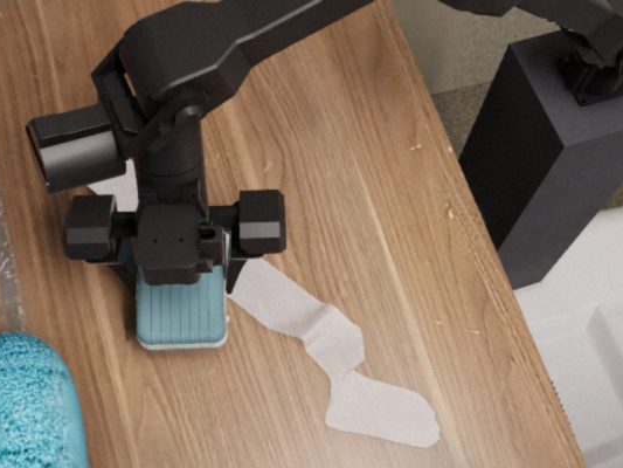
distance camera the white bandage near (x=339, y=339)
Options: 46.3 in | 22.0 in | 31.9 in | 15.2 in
31.9 in
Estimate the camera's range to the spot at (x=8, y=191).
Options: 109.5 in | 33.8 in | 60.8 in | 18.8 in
33.8 in
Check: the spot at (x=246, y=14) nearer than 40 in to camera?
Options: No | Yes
Yes
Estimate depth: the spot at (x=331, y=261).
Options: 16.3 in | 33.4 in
33.4 in
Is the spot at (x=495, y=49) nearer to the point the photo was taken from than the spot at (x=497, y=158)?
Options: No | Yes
No
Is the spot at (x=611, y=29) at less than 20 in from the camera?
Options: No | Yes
No
